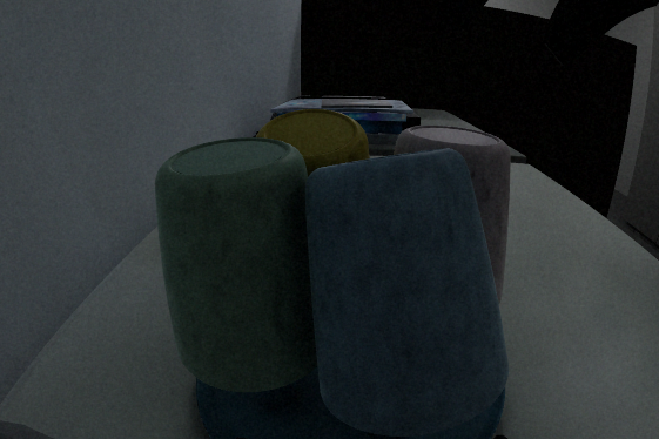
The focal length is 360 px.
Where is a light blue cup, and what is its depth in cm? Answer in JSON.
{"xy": [382, 298], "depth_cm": 9.7}
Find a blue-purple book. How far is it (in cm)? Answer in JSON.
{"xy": [384, 115], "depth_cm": 69.6}
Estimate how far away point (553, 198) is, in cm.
50.8
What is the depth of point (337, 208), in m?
0.099
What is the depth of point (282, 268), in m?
0.119
